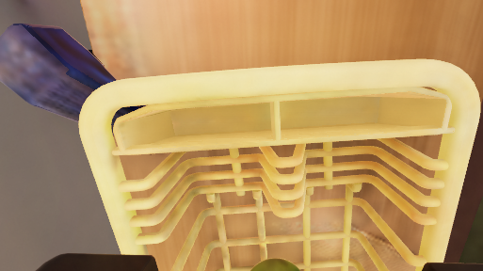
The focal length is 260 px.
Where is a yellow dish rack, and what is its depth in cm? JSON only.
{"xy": [454, 107], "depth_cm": 8.6}
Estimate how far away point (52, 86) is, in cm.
9.3
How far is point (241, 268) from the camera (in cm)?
17.6
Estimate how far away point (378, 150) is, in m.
0.127
